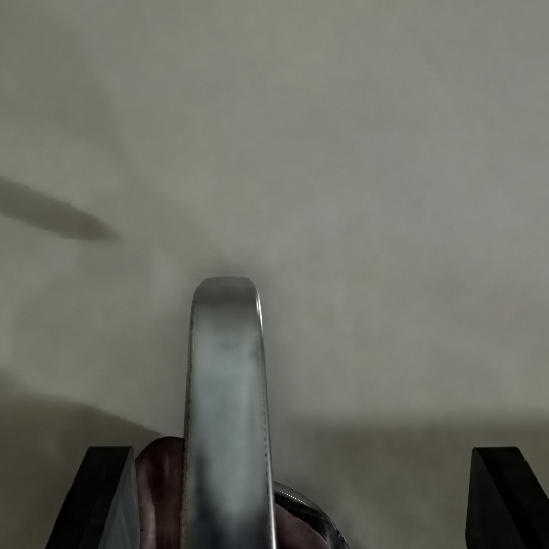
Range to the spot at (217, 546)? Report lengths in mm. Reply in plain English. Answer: Seen from the camera, the spot at (217, 546) lies at a depth of 173 millimeters.
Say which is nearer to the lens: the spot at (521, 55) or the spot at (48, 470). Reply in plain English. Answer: Looking at the spot at (521, 55) and the spot at (48, 470), what sits nearer the lens is the spot at (48, 470).
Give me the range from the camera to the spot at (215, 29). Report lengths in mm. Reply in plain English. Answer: The estimated depth of the spot at (215, 29) from the camera is 268 millimeters.
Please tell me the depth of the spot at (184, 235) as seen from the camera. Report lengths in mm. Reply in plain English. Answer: The spot at (184, 235) is at a depth of 252 millimeters.
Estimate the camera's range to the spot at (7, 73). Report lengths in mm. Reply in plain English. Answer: The range from the camera to the spot at (7, 73) is 259 millimeters.
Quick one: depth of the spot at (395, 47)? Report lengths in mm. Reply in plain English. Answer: Along the camera's viewing axis, the spot at (395, 47) is 272 millimeters out.
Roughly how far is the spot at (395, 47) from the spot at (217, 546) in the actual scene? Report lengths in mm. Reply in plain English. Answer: The distance of the spot at (395, 47) from the spot at (217, 546) is about 205 millimeters.
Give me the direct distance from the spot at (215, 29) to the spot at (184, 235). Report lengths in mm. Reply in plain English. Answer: The distance separating the spot at (215, 29) and the spot at (184, 235) is roughly 91 millimeters.
